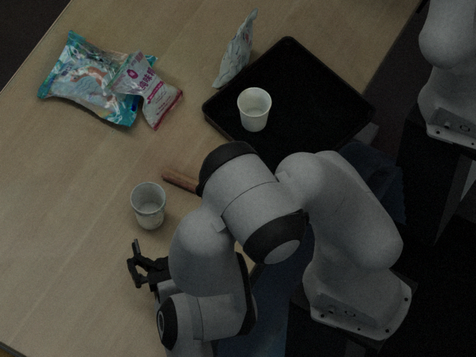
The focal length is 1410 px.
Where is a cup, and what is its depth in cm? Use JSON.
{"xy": [149, 192], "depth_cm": 293.4}
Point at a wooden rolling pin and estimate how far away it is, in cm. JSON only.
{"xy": [172, 173], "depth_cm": 298.8}
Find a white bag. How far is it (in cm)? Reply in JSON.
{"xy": [241, 42], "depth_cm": 300.4}
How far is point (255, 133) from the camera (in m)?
3.06
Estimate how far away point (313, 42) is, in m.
3.17
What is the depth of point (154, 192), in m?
2.93
